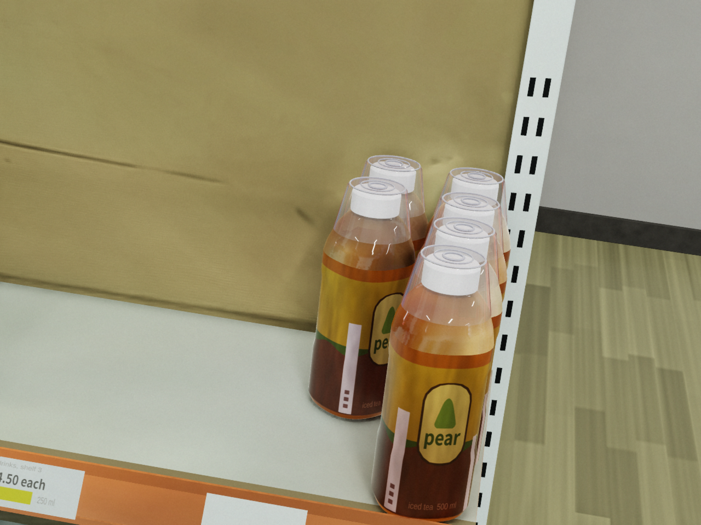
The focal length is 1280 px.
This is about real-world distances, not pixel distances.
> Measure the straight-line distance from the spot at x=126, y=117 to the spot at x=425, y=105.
about 25.6 cm
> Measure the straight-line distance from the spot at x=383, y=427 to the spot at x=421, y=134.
about 29.9 cm
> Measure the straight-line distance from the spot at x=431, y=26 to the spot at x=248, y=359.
about 32.2 cm
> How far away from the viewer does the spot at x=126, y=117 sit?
about 109.1 cm
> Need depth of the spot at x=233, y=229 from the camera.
about 113.3 cm
